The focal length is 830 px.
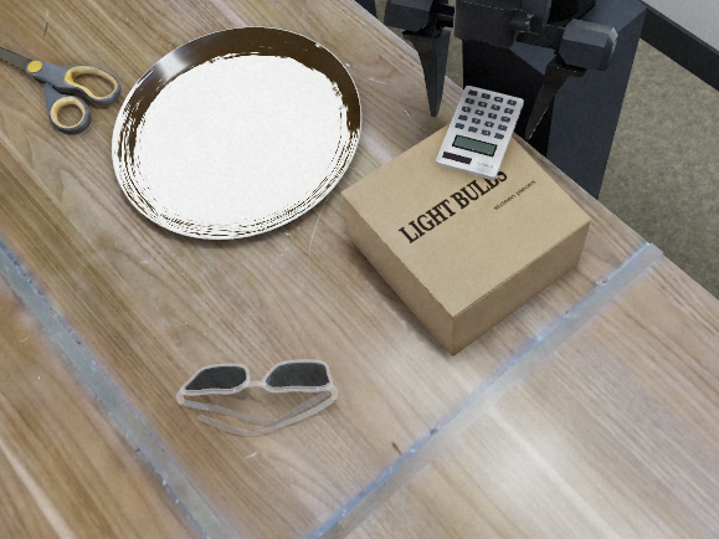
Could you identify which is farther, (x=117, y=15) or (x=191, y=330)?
(x=117, y=15)

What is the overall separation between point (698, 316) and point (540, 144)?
317 millimetres

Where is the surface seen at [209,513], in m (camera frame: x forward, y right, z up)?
(0.711, -0.128, -0.208)

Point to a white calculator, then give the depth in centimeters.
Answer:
[477,132], 73.2 centimeters

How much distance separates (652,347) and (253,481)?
1.203 feet

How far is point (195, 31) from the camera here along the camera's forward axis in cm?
94.7

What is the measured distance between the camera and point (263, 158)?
0.857 m

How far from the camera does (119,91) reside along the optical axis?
91.2 cm

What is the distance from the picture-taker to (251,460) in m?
0.726

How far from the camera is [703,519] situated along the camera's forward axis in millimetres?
657

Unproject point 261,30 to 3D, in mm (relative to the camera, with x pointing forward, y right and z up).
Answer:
(915, -107, 260)

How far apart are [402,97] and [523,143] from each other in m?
0.137

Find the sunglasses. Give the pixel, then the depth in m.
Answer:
[224,379], 0.740 m

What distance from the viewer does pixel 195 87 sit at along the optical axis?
35.75 inches

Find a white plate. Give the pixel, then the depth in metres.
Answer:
[241,102], 0.892 metres

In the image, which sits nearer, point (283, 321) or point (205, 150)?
point (283, 321)

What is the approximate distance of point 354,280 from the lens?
788 mm

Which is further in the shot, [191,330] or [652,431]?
[191,330]

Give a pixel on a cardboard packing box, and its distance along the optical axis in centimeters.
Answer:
(486, 239), 69.3 centimeters

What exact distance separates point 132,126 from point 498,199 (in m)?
0.411

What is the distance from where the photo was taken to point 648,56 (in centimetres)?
190.0
